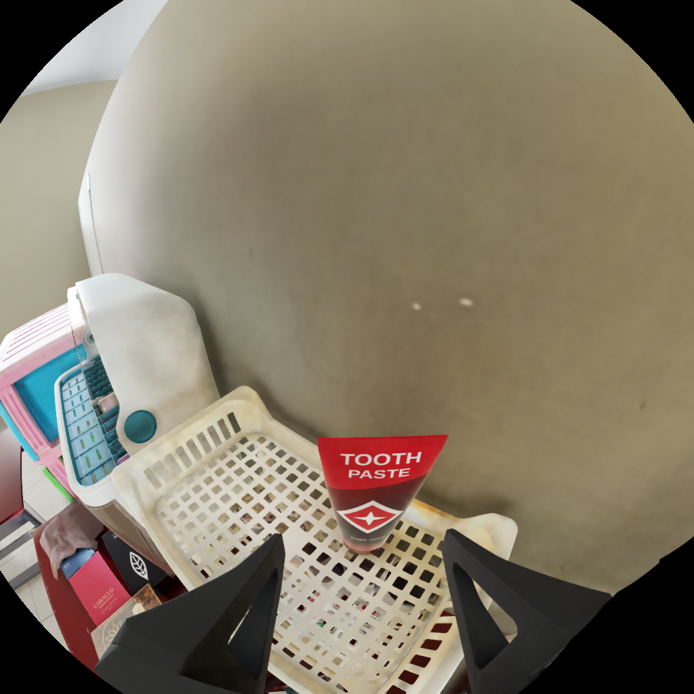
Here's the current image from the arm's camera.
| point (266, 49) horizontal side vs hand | left |
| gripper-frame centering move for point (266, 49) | left: 65 mm, up: 290 mm |
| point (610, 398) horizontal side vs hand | right |
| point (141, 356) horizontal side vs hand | left |
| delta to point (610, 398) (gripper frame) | right: 123 mm, up: 56 mm, forward: 8 mm |
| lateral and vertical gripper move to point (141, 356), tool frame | left: 210 mm, up: 53 mm |
